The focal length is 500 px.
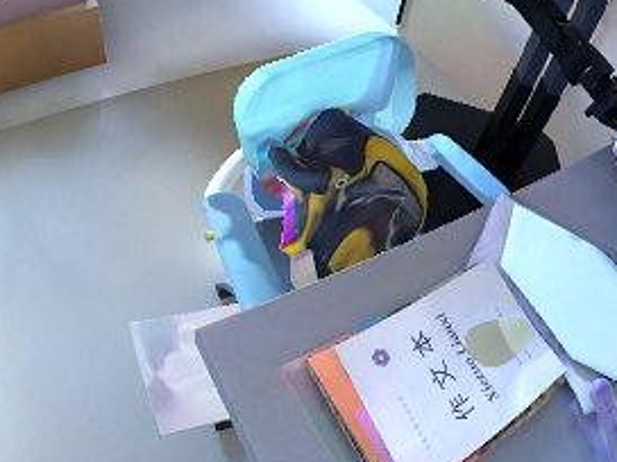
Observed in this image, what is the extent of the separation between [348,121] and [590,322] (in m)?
0.58

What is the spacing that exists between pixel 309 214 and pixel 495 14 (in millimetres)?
1660

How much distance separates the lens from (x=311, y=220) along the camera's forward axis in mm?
793

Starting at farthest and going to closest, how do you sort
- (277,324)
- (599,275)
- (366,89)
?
(366,89), (599,275), (277,324)

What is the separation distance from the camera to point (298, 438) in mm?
497

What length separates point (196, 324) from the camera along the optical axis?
2.907 ft

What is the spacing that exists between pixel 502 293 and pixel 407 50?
0.59m

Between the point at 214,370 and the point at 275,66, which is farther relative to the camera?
the point at 275,66

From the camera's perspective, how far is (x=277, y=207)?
1.10 m

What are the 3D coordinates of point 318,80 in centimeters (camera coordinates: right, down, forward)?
(2.5, -28.7, 92.0)

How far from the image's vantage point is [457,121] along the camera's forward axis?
66.87 inches

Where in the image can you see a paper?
(502, 214)

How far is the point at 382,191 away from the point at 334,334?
344 mm

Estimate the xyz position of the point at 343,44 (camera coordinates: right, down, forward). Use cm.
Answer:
(8.0, -36.9, 94.1)

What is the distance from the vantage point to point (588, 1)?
106.8 centimetres

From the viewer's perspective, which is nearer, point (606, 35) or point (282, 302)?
point (282, 302)

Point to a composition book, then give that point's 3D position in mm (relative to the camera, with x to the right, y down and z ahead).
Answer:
(429, 383), at (142, 171, 536)

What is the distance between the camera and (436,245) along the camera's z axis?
68.5 cm

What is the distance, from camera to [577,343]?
2.001 feet
